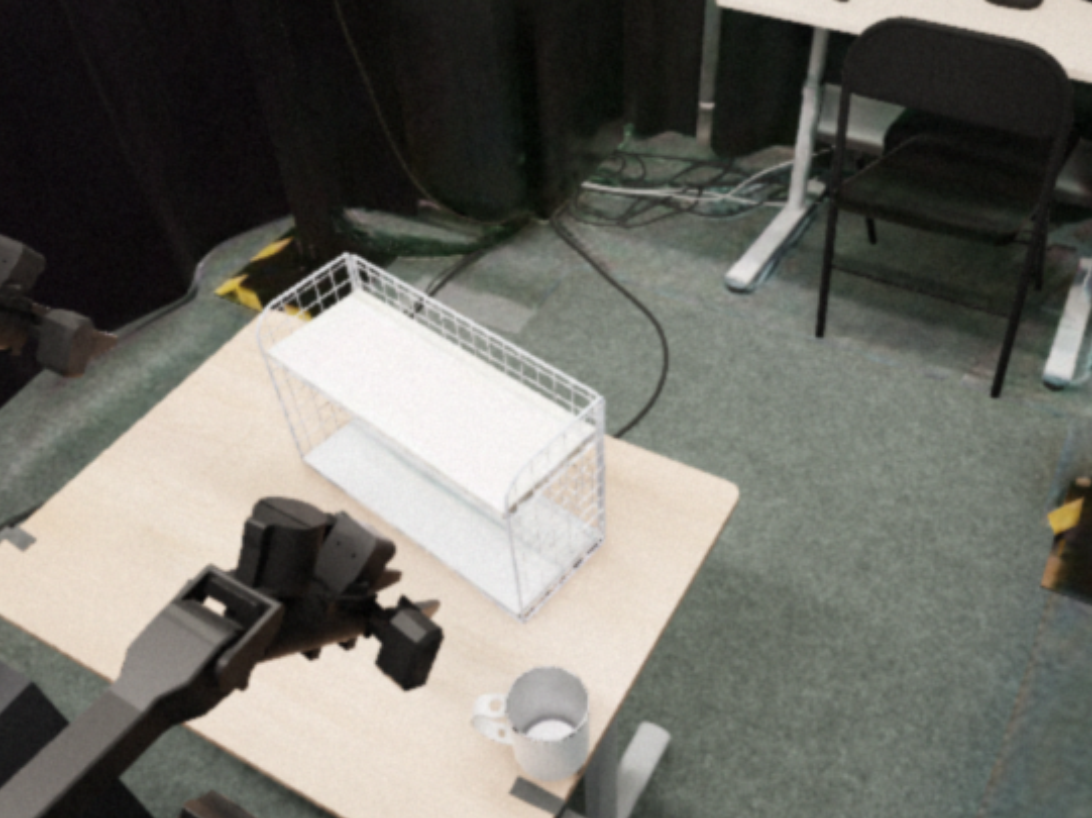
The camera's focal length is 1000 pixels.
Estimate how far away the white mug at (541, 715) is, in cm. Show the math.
True size: about 10.6 cm
Opposite edges: (509, 689), (587, 752)
Size in pixels = sqrt((587 - 509)^2 + (752 - 689)^2) = 100 px
Depth = focal length * true size / size in pixels = 1000 * 10.6 / 100 = 106.0 cm
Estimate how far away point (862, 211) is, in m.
2.06
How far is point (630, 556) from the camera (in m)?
1.22
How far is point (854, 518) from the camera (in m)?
2.08
